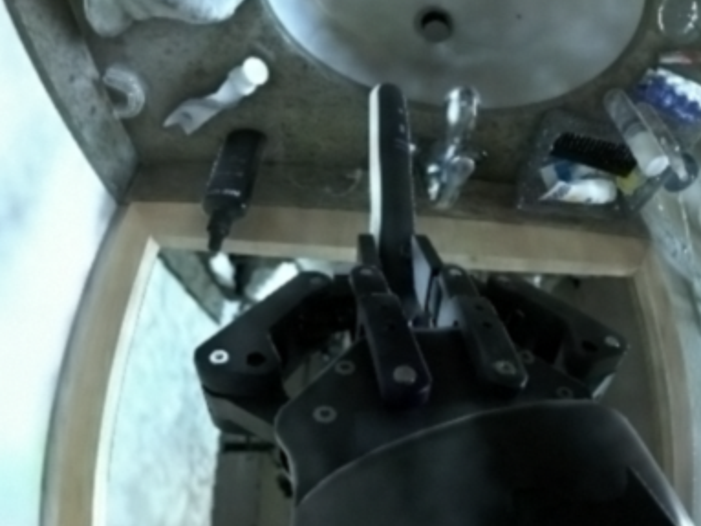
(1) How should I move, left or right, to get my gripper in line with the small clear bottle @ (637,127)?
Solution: right
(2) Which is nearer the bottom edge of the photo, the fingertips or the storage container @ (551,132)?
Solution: the fingertips
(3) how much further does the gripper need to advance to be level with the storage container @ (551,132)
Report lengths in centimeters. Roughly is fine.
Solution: roughly 21 cm
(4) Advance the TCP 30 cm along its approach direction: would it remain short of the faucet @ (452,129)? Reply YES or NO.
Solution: NO
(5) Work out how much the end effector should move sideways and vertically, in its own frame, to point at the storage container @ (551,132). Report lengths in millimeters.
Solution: right: 222 mm, up: 50 mm
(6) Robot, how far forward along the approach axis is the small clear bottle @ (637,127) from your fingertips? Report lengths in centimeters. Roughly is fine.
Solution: roughly 15 cm
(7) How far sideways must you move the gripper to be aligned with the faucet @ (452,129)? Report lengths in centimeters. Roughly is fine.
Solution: right: 9 cm
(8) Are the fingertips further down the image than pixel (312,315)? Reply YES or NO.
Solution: NO
